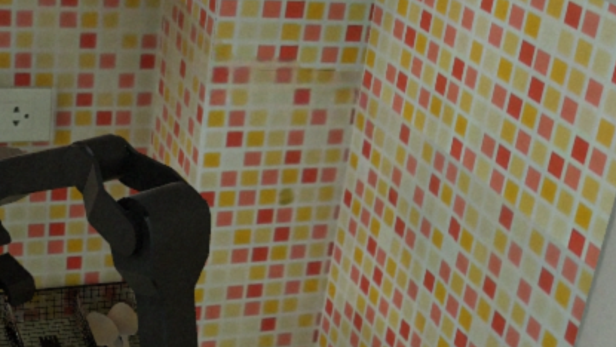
How far back from the lens is point (95, 261), in meters? A rough figure will do. Digits only. Answer: 1.4
In this photo, does point (379, 338) lie less than 0.51 meters from the point the shot was taken from? (yes/no) Answer: no
Quick check: how far is point (380, 8) from point (95, 261), in meters? A rough figure will do. Digits only. Answer: 0.5
Let me know whether point (247, 31) is farther from the camera than 2 meters. (yes/no) Answer: no
how far away is point (71, 63) from the camera in this shot
Measure in meters. A rough figure will do. Digits only. Answer: 1.3
Find the real distance, not the image one, between point (379, 338) and point (71, 63). Measure in meters. A rough figure will do. Digits only. Answer: 0.5
please estimate depth for point (257, 97)
Measure in meters. A rough figure will do. Digits only. Answer: 1.2
